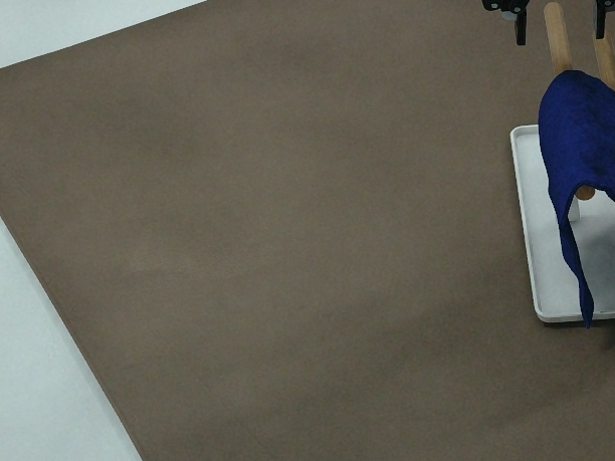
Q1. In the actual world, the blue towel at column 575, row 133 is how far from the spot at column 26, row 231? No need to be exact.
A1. 0.5 m.

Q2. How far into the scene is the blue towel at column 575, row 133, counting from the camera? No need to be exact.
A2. 1.6 m.

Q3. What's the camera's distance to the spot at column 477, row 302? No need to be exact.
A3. 1.7 m.

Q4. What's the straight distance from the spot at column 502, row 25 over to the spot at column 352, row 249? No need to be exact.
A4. 0.3 m.

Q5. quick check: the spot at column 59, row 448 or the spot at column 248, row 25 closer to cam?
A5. The spot at column 59, row 448.

